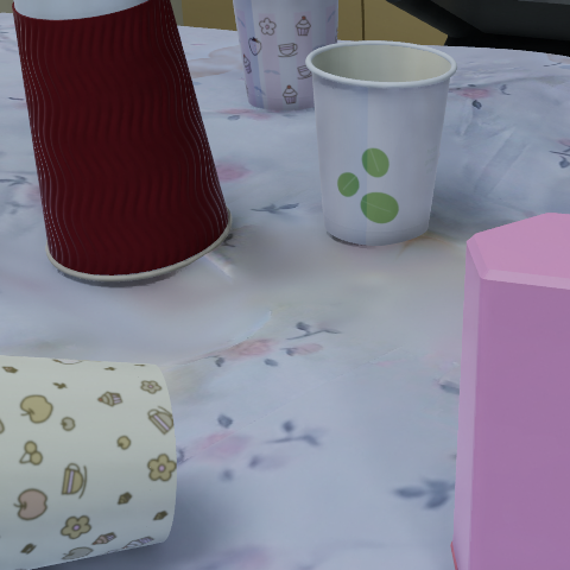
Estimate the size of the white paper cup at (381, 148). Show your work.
Real span ≈ 10.1 cm
Edge pixels: (381, 40), (381, 245)
Span in the image = 245 − 40 = 205 px
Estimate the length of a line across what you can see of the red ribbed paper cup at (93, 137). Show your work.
Real span ≈ 7.5 cm
Edge pixels: (33, 146), (203, 122)
Span in the image = √((203 − 33)² + (146 − 122)²) = 172 px
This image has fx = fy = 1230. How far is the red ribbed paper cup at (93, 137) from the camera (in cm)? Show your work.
Depth = focal length × real span / span in the image = 1230 × 7.5 / 172 = 53.6 cm
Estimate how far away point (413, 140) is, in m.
0.550
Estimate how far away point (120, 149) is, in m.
0.527
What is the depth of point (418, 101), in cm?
54.1
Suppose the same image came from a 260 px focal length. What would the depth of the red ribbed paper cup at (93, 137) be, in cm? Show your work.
Depth = focal length × real span / span in the image = 260 × 7.5 / 172 = 11.3 cm
